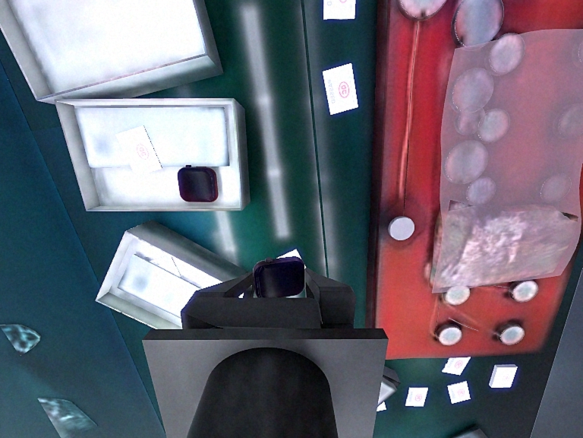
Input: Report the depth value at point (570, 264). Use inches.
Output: 10.9 inches
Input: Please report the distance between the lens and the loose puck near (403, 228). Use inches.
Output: 10.2 inches
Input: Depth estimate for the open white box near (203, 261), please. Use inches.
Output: 11.0 inches
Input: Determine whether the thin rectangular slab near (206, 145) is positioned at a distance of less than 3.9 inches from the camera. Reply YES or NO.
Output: NO
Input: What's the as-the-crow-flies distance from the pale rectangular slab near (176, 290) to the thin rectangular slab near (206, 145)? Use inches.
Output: 7.7 inches
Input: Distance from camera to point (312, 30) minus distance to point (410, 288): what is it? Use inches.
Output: -2.2 inches
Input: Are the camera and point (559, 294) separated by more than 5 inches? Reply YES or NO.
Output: YES
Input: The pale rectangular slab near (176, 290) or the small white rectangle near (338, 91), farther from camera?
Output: the pale rectangular slab
